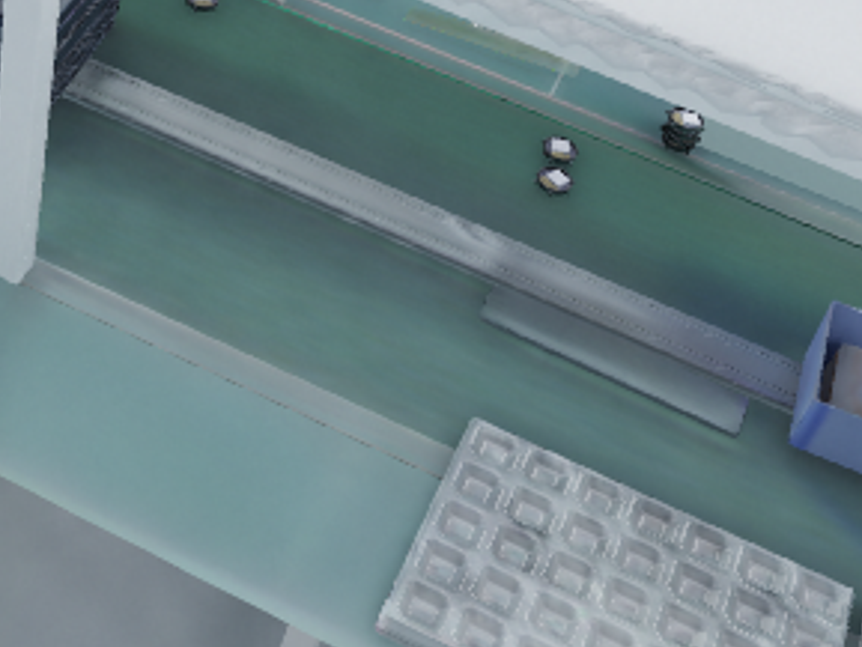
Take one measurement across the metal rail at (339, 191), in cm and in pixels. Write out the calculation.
Real size ≈ 89.2 cm
Opposite edges: (75, 78), (799, 390)
Size in the image = √((799 - 75)² + (390 - 78)²) = 788 px
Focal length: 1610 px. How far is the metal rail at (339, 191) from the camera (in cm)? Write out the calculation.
Depth = focal length × real size / size in the image = 1610 × 89.2 / 788 = 182.2 cm
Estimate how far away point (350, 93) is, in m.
1.987
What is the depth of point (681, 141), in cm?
198.4
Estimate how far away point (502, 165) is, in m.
1.940
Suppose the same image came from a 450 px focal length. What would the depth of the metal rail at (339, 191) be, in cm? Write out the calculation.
Depth = focal length × real size / size in the image = 450 × 89.2 / 788 = 50.9 cm
